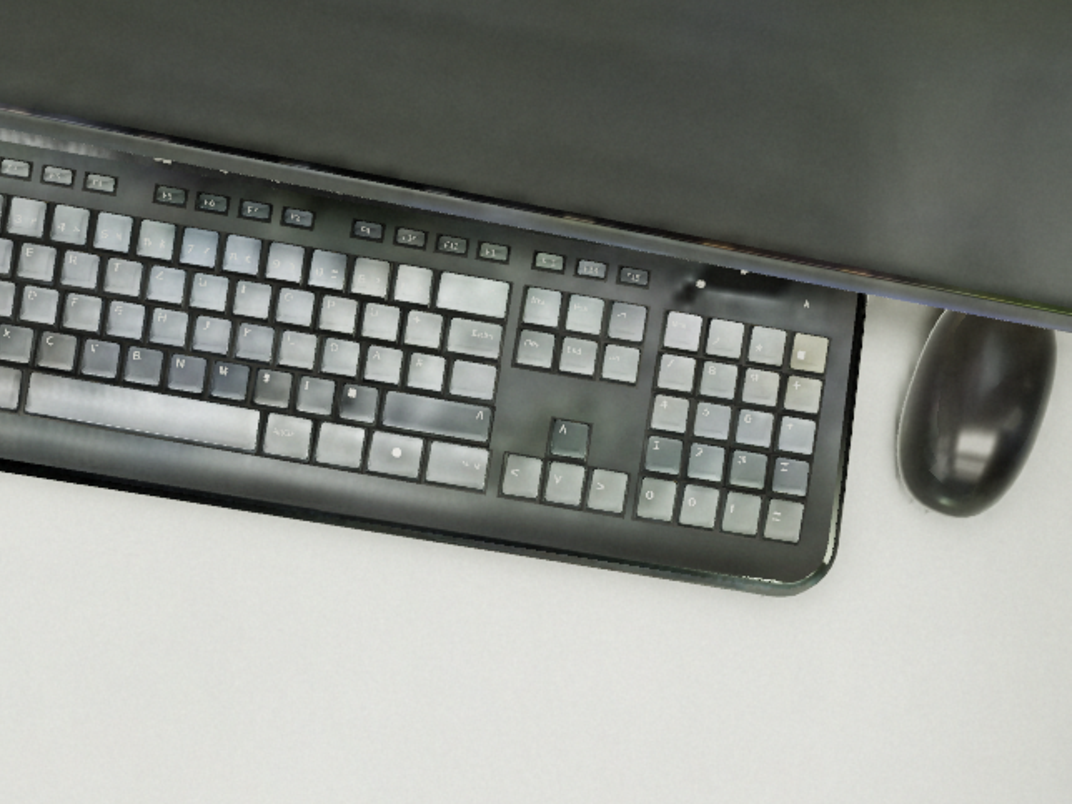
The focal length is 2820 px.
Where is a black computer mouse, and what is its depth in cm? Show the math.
Pixel: (992, 362)
Edge pixels: (907, 395), (1038, 435)
Apparent size = sqrt((1038 - 907)^2 + (435 - 395)^2) = 137 px
Actual size: about 6.0 cm
Depth = focal length * actual size / apparent size = 2820 * 6.0 / 137 = 123.5 cm
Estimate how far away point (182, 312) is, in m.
1.23
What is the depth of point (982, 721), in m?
1.25
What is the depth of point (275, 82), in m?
0.98
